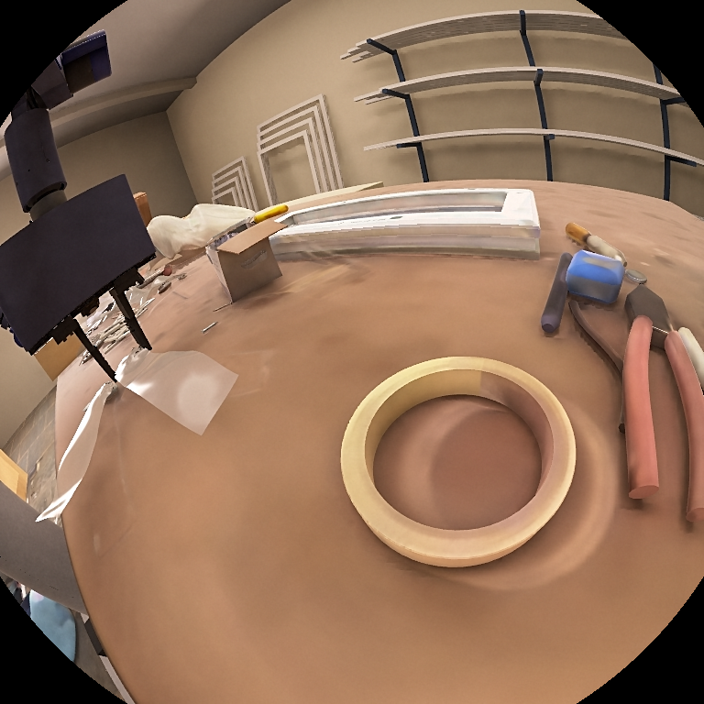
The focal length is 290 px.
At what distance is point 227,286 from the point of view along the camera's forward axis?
33.0 centimetres

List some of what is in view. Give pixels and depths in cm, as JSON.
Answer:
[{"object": "blue tape measure", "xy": [588, 273], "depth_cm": 16.4}, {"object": "pink-handled pliers", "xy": [642, 445], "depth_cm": 7.1}]

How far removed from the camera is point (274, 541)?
104mm

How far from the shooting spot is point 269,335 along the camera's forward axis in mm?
250

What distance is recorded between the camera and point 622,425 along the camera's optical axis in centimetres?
9.0

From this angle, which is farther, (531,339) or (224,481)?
(531,339)

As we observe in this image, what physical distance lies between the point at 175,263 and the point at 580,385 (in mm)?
1051

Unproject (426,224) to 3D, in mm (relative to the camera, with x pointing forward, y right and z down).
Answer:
(288, 82, -141)

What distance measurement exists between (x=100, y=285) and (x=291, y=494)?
0.218 metres

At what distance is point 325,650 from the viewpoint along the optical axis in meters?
0.063

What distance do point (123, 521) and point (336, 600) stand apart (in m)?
0.145

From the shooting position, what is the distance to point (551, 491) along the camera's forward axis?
0.075 m

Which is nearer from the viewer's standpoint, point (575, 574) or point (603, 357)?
point (575, 574)

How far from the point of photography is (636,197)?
1.452 feet

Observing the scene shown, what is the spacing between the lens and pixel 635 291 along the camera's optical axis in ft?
0.462

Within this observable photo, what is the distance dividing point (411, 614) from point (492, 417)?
0.097m

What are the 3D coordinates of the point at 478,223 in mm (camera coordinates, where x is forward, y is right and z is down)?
(257, 130, -133)

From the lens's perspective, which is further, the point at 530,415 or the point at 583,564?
the point at 530,415
